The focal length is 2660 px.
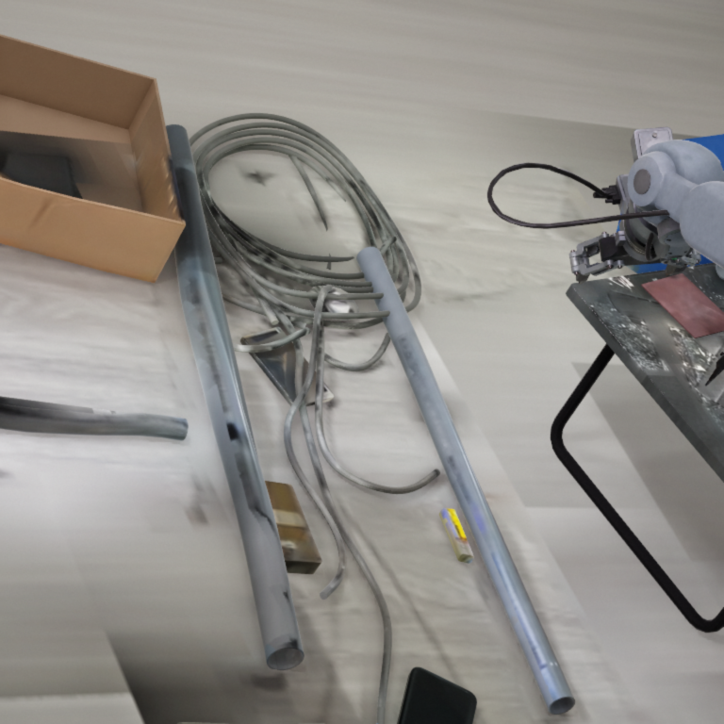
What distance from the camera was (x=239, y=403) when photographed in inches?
122.96

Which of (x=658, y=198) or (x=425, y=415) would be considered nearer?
(x=658, y=198)

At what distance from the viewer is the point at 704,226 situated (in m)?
2.643

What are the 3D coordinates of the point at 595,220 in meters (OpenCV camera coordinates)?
(0.240, -0.146, 2.734)

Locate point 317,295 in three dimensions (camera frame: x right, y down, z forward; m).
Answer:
(-0.057, -0.085, 3.379)

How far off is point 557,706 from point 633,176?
663 mm

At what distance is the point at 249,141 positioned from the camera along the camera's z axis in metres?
3.588

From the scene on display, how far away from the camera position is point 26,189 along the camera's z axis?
10.355ft

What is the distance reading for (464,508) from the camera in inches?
126.59

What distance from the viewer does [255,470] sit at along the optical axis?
3039mm

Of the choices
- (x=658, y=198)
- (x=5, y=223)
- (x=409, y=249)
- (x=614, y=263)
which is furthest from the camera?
(x=409, y=249)

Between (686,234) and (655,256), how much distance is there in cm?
19.3

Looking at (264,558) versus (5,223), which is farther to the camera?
(5,223)

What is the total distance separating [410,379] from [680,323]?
346mm

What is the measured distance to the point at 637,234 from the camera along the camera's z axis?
2837mm

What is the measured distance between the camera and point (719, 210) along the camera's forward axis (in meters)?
2.627

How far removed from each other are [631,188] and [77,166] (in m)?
0.909
